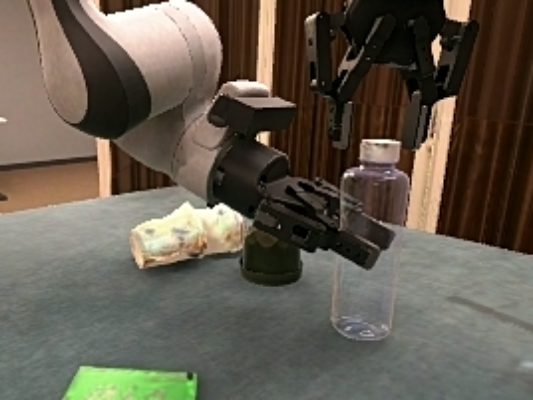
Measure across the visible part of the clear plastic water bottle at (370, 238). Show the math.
True span ≈ 15.9 cm
Endpoints: (363, 339), (376, 161)
Span in the image = √((376 − 363)² + (339 − 161)²) = 178 px
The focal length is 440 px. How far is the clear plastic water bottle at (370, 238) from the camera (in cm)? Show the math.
Distance from the camera = focal length × true span / span in the image = 440 × 15.9 / 178 = 39.3 cm
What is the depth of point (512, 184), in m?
0.953
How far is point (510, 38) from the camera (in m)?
0.884
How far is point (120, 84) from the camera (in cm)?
34.6
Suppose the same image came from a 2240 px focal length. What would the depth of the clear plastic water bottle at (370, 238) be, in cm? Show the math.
Distance from the camera = focal length × true span / span in the image = 2240 × 15.9 / 178 = 200.1 cm
